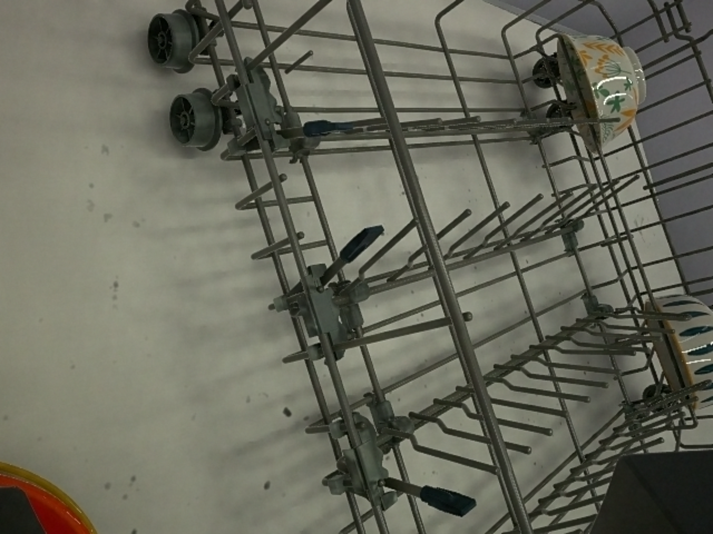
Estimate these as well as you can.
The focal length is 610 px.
Seen from the camera, pixel 205,265 lies at a depth of 0.351 metres.
The distance from the camera to the grey wire dish rack at 192,32 comes out to 0.341 metres.
distance from pixel 518,406 to the grey wire dish rack at 192,32 is roughly 0.287 metres
In the real scene, pixel 468,303 and pixel 311,304 are separated by 0.250 metres, point to point.
Measured from the camera, pixel 468,303 is 0.512 metres away.
The range from the camera to pixel 257,162 is 0.395 metres.
Measured in 3D, the distance from pixel 273,308 to pixel 205,265 is 0.057 metres.
